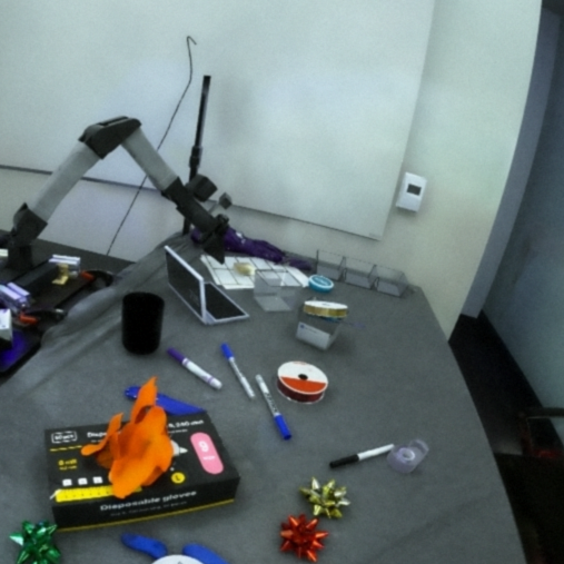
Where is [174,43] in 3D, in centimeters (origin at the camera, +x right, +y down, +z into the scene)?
(-36.2, -86.4, 127.7)

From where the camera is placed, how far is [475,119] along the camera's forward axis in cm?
125.6

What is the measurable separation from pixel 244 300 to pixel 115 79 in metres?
1.010

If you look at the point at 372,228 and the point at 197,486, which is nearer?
the point at 197,486

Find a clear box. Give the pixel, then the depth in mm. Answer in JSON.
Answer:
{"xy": [270, 292], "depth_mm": 1008}

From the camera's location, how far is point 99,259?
110.7 cm

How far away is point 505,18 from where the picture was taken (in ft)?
3.611

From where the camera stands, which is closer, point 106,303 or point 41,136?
point 106,303

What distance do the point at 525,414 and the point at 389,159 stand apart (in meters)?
0.940

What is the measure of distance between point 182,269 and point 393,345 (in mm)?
560

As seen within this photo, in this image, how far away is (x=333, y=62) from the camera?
1.252 m

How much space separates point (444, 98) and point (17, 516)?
5.074ft

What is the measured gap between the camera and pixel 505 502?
0.589m

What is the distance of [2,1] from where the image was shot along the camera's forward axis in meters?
1.227

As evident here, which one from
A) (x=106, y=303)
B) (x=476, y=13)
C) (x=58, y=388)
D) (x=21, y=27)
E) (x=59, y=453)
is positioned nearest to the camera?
(x=59, y=453)

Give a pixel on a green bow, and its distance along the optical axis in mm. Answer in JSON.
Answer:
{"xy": [38, 538], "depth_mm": 345}

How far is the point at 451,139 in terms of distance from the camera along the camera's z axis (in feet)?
4.249

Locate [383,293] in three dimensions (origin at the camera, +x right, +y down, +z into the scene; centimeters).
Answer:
(33.9, 3.5, 135.2)

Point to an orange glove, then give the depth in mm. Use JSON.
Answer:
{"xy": [146, 445], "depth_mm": 457}

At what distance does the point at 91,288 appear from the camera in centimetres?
94.6
